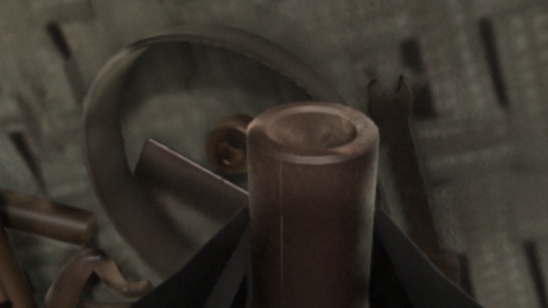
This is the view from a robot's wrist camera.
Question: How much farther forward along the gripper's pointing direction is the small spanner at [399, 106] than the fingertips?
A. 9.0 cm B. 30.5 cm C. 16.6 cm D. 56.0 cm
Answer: A.

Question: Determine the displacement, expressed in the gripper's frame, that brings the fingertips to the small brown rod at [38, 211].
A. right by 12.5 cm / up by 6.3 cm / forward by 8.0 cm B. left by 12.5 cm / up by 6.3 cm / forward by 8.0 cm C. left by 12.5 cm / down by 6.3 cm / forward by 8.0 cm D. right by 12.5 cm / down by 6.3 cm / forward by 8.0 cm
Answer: C.

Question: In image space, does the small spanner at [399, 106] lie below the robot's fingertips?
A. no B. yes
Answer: A.

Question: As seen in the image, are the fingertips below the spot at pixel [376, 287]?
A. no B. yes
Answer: A.

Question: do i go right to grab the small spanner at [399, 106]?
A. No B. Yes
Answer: B.

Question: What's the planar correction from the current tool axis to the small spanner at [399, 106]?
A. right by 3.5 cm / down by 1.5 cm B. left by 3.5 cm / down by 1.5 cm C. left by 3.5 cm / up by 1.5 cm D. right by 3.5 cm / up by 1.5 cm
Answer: A.

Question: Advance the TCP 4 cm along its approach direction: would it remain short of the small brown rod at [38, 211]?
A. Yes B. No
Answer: A.

